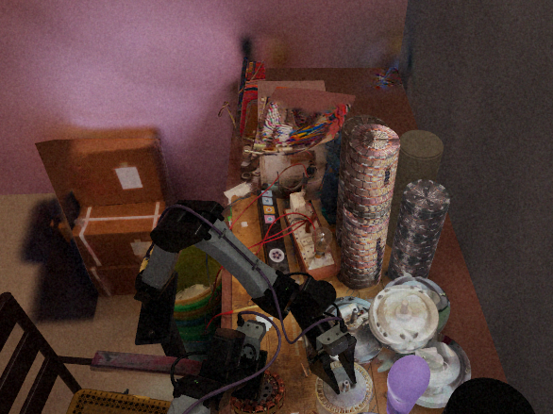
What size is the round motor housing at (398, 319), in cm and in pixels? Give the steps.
Actual size ≈ 16.9 cm
Edges: (368, 319), (438, 319)
Apparent size = 438 - 368 = 70 px
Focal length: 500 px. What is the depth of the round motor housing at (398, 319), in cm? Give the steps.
Distance from the camera = focal length × actual size / apparent size = 500 × 16.9 / 70 = 120.7 cm
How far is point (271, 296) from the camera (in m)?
1.037
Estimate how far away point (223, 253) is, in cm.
99.0
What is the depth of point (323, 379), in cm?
108.5
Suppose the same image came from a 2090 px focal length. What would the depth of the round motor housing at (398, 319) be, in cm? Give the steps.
Distance from the camera = focal length × actual size / apparent size = 2090 × 16.9 / 70 = 504.6 cm
